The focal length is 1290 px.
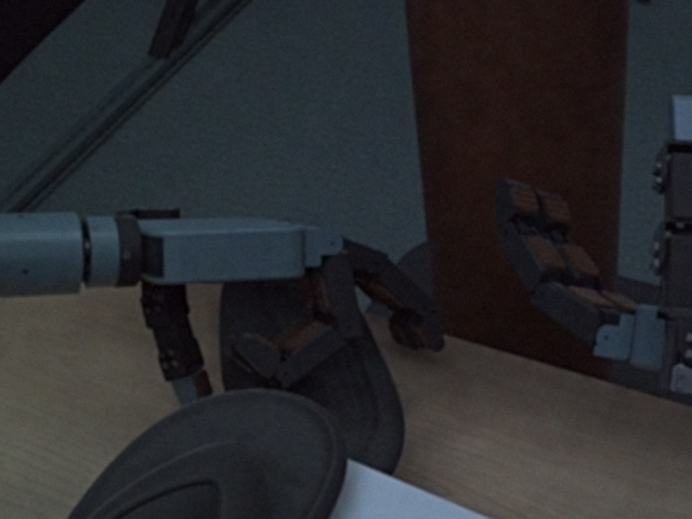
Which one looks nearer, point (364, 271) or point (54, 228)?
point (54, 228)

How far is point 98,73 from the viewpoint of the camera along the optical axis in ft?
7.408

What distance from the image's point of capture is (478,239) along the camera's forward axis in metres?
0.953

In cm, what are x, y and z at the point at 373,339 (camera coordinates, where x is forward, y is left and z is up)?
(87.2, -1.8, -5.4)

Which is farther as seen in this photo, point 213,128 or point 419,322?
point 213,128

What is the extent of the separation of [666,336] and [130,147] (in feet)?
5.302

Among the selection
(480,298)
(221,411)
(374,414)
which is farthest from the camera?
(480,298)

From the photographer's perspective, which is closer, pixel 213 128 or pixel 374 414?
pixel 374 414

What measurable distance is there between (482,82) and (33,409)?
1.284ft

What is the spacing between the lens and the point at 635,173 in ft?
6.298

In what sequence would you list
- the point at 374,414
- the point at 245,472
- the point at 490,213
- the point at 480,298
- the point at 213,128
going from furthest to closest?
the point at 213,128, the point at 480,298, the point at 490,213, the point at 374,414, the point at 245,472

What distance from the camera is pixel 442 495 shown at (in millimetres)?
836

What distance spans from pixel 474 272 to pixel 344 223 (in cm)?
94.0

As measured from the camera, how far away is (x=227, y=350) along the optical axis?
2.558 feet

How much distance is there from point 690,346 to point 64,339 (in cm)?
55.5

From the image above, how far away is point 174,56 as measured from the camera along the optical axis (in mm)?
2209

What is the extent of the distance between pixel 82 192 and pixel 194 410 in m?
1.422

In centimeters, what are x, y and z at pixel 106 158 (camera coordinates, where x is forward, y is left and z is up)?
(208.5, 38.2, 16.2)

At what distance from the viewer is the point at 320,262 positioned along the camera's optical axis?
762mm

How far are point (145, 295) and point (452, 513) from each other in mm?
301

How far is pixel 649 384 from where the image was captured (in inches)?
50.78

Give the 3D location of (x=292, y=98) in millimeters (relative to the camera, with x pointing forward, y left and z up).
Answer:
(2147, 88, 269)

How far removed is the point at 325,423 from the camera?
2.111ft
